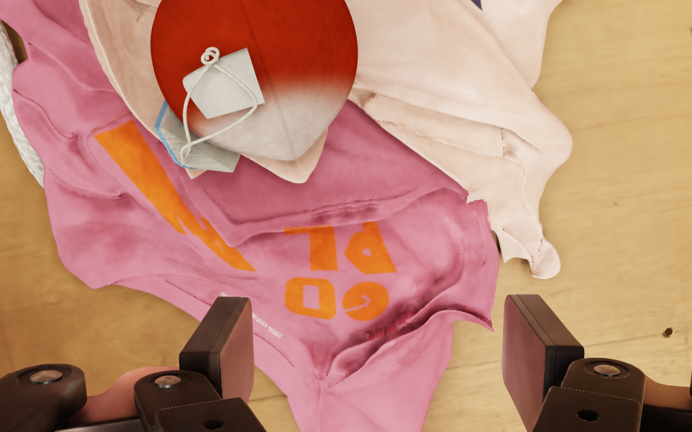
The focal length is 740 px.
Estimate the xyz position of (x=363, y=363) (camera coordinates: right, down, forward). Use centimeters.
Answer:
(0.9, 7.4, 36.8)

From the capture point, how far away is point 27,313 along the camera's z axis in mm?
398

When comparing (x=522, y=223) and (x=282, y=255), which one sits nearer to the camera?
(x=282, y=255)

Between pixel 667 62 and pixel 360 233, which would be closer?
pixel 360 233

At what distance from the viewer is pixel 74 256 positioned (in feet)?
1.218

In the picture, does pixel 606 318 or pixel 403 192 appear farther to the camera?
pixel 606 318

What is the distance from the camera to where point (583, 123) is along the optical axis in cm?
38.2

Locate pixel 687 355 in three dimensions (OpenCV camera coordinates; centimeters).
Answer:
(19.2, 7.8, 41.3)

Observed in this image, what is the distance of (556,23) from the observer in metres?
0.371

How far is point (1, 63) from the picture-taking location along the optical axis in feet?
1.121

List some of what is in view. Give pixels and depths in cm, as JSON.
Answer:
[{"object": "red radish", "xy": [249, 59], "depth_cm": 24.3}]

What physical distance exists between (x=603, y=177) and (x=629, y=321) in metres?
0.084

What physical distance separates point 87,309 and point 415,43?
8.89 inches

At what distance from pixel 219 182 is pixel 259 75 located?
0.270ft

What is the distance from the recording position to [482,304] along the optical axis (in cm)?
32.9

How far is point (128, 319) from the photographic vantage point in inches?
15.77

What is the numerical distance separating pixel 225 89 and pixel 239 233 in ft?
0.276

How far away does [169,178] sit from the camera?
0.328 m
